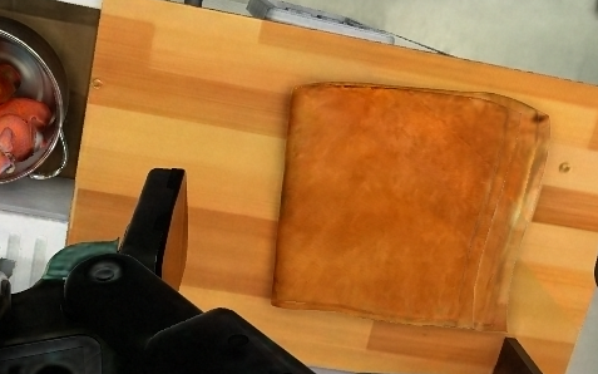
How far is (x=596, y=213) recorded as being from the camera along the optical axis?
0.589m

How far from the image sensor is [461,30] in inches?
44.37

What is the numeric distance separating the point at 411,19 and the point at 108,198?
2.287 feet

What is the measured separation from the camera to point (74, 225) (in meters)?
0.533

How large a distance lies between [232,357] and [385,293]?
0.494m

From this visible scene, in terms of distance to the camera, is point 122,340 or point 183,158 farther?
point 183,158

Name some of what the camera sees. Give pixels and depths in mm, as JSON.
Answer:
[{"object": "pink red toy", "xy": [25, 126], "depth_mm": 560}, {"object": "orange cloth", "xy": [357, 206], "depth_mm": 551}]

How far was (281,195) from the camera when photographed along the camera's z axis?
1.780 feet

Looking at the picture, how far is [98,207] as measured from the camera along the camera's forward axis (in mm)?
531

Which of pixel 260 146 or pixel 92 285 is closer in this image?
pixel 92 285

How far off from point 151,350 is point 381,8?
3.449 feet

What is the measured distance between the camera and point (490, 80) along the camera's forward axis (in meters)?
0.546

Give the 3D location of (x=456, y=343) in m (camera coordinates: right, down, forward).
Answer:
(0.122, 0.120, 0.605)

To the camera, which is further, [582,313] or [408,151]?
[582,313]

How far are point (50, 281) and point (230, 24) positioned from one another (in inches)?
16.13

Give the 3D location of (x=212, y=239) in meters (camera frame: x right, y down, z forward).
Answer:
(-0.062, 0.037, 0.551)

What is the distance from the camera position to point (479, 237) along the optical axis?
573 mm

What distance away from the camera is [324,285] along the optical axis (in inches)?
22.27
